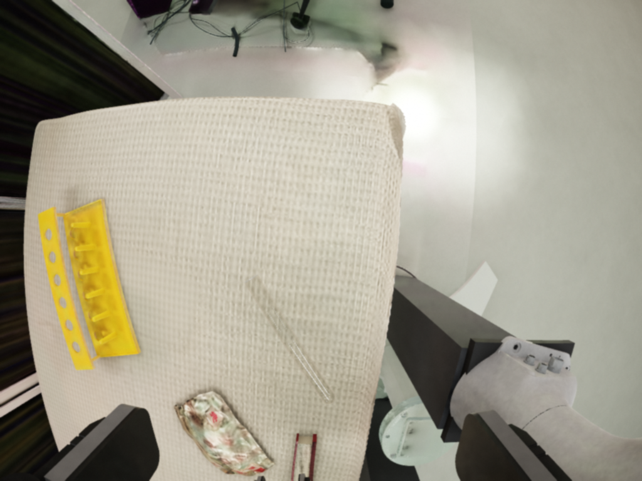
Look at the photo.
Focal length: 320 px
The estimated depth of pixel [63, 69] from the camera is 551 mm.
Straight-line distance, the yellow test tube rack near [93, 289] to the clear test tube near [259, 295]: 269 mm.
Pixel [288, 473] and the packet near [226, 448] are 112 mm apart.
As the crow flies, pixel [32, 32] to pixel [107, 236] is 562 mm.
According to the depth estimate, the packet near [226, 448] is 386 mm from the camera.
